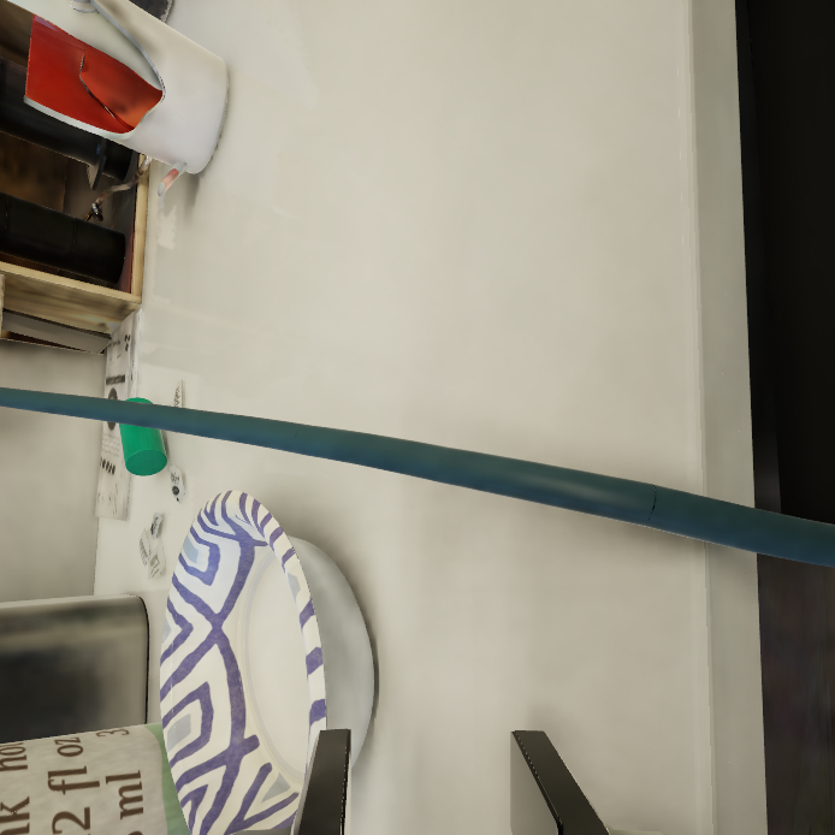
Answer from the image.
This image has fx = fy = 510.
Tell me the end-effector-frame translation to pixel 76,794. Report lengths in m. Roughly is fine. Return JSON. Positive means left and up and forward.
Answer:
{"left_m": 0.14, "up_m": -0.07, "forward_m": 0.12}
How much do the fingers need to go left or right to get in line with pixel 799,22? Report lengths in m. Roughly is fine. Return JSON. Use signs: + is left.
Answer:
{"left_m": -0.11}
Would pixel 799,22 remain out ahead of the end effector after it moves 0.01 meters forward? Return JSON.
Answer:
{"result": true}
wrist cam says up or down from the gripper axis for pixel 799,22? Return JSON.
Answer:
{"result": "up"}
